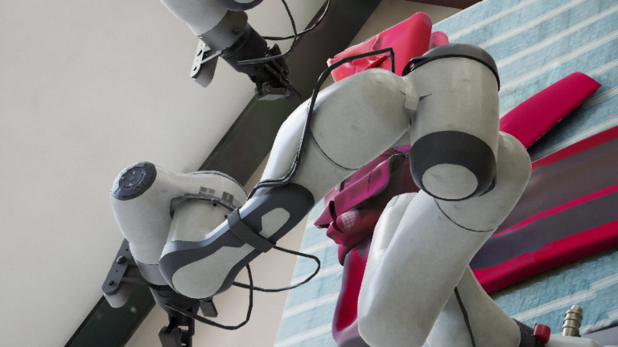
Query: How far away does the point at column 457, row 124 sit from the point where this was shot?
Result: 2.24 meters
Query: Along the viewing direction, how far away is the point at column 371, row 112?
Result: 2.26 meters
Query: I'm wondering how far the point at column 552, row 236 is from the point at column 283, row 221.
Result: 0.74 meters
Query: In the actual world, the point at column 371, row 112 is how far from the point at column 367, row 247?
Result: 1.05 meters
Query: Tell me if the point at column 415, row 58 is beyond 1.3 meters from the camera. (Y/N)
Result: Y
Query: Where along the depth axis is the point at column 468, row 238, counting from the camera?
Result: 2.40 meters
